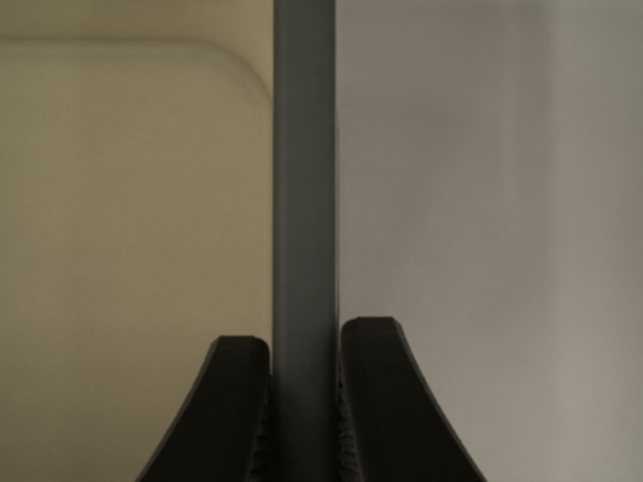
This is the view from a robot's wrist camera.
Please estimate how far point (229,59) lies from point (387,460).
(a) 252 mm
(b) 153 mm
Answer: (a) 252 mm
How far away does point (355,137) sit from the point where this was shot?
(a) 315 mm
(b) 587 mm
(c) 1091 mm
(d) 169 mm
Answer: (a) 315 mm
Does the camera see point (387,460) at a greater distance than point (538,356)?
(a) Yes
(b) No
Answer: (b) No
Find the distance between point (444,288) and the camera.
(a) 681 mm
(b) 311 mm
(c) 1487 mm
Answer: (b) 311 mm
So how far away from us is point (422,111) in this picture?
(a) 316 mm
(b) 3318 mm
(c) 1516 mm
(d) 692 mm
Answer: (a) 316 mm
Give me the range from the camera to point (531,7).
(a) 218 mm
(b) 149 mm
(c) 102 mm
(d) 319 mm
Answer: (d) 319 mm
